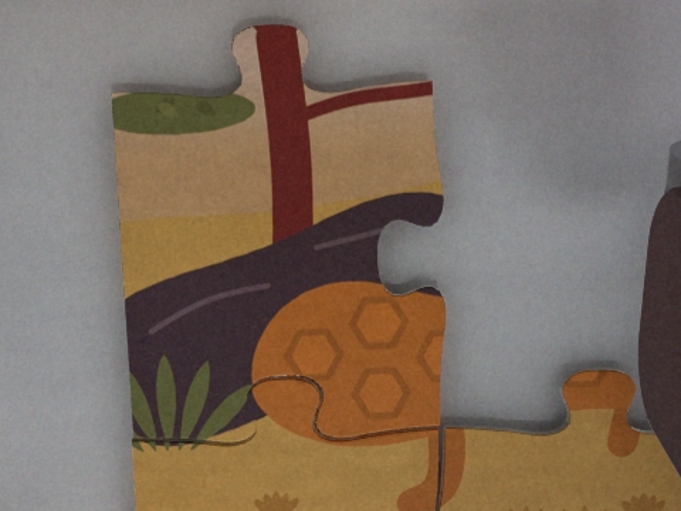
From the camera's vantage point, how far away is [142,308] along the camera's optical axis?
0.144 metres

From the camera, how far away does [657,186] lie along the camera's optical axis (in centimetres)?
14.8

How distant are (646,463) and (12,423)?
0.108m

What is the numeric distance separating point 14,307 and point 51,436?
2.3cm

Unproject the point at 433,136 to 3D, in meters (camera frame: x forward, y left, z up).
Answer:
(0.143, -0.015, 0.019)

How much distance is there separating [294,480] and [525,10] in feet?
0.285

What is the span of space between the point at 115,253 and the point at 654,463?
98 millimetres

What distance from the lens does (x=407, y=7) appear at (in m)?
0.143

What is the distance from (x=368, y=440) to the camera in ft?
0.487

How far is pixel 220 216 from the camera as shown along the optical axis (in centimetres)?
14.3

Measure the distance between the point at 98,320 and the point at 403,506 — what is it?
0.061 meters

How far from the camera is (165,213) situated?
143 mm

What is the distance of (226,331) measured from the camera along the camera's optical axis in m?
0.145

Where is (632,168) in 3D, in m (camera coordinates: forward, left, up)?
(0.148, -0.048, 0.015)

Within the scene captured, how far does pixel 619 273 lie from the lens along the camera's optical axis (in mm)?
150

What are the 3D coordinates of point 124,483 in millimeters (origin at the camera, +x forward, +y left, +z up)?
(150, 37, -39)

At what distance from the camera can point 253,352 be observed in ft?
0.479
